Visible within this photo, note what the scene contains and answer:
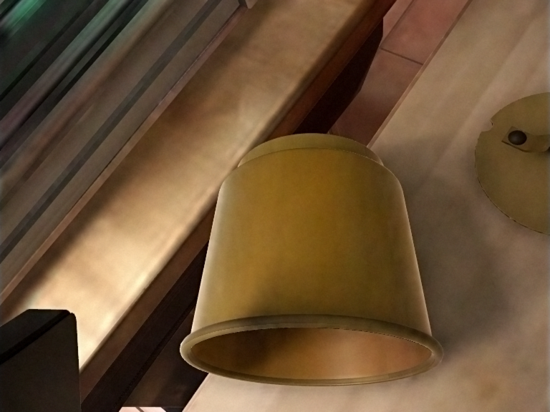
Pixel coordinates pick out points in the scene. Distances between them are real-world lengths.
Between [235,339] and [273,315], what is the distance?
0.190 ft

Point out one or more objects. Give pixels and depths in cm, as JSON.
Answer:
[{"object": "olive brown cup", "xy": [299, 257], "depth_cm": 11.5}]

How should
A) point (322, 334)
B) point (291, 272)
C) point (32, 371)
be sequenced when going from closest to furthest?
1. point (32, 371)
2. point (291, 272)
3. point (322, 334)

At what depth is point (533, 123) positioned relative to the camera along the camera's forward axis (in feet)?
0.59

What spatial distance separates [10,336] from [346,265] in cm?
7.1

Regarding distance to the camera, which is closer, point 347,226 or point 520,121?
point 347,226

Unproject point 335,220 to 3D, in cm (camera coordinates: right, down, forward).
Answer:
(1.5, 0.4, 12.1)

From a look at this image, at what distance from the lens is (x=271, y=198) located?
127mm

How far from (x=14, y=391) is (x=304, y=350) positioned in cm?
11.7

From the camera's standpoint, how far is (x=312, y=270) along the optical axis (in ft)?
0.37

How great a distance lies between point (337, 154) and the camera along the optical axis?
133 millimetres

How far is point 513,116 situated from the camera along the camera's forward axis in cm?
18.4

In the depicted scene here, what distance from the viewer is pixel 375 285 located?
11.4 centimetres

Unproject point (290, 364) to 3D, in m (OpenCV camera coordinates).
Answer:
(0.005, 0.053, 0.165)

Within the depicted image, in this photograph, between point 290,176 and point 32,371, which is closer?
point 32,371

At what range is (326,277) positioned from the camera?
0.11m

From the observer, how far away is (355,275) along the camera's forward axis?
11.3cm

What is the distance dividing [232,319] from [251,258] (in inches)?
0.60
